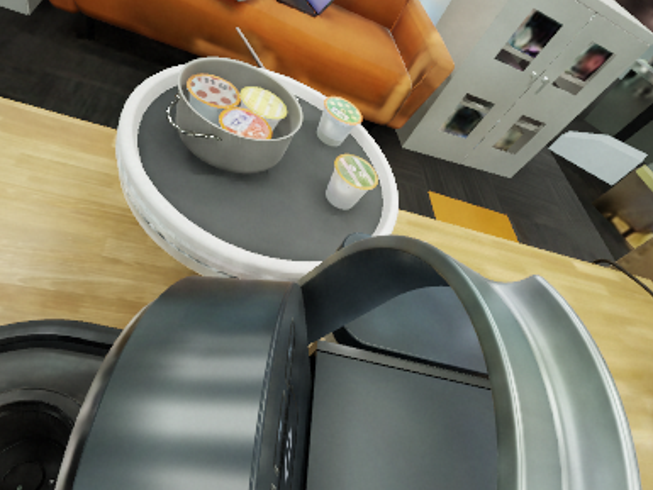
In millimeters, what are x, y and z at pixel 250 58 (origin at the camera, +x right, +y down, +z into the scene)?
(-335, -834, 1766)

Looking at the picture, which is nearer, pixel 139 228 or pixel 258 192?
pixel 258 192

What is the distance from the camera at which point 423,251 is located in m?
0.103

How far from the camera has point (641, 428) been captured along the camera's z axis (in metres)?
0.717

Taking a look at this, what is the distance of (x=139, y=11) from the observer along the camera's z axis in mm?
1589

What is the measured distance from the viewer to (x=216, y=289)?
11.5 centimetres

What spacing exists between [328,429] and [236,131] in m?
0.281

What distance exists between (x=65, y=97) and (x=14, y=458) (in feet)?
5.761

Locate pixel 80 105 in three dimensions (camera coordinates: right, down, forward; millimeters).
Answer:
(-950, -542, 1575)

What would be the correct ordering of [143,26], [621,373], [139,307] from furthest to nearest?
[143,26] → [621,373] → [139,307]

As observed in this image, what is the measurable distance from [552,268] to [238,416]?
0.986 meters

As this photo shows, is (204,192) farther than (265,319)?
Yes

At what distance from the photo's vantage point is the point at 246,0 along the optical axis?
165.9cm

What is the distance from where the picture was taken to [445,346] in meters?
0.229

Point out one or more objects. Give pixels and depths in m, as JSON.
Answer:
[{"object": "coffee pod", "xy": [336, 131], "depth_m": 0.473}, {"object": "silver pot", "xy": [202, 136], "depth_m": 0.351}]

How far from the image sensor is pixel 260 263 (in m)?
0.338

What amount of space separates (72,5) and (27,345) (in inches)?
75.34

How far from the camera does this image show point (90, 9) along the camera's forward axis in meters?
1.575
